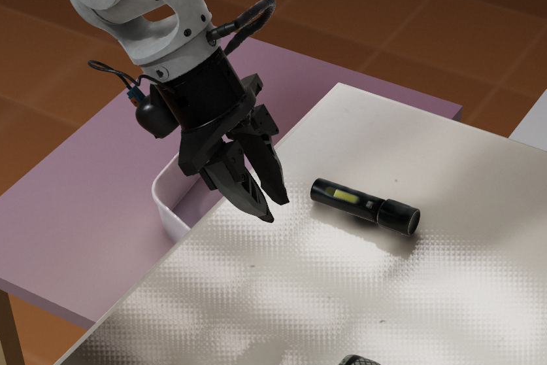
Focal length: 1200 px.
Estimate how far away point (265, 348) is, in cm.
117.0
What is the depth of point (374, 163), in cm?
135.8
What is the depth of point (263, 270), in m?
1.246
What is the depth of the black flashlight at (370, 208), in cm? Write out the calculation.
Real size ≈ 12.2 cm
Edges: (311, 188), (418, 224)
Apparent size = √((418 - 311)² + (224 - 188)²) = 113 px
Depth = focal length · real size / apparent size = 1200 · 12.2 / 113 = 129.6 cm
